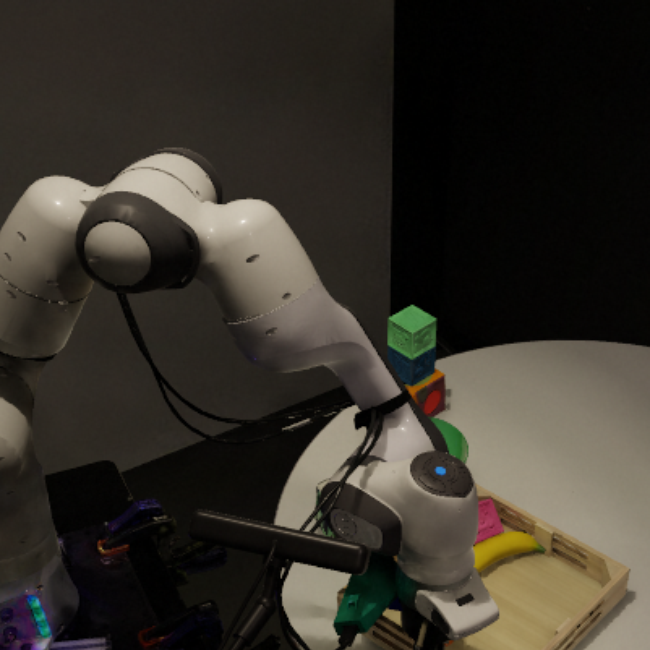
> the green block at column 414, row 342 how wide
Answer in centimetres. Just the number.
8
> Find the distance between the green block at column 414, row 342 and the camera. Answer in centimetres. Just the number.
222
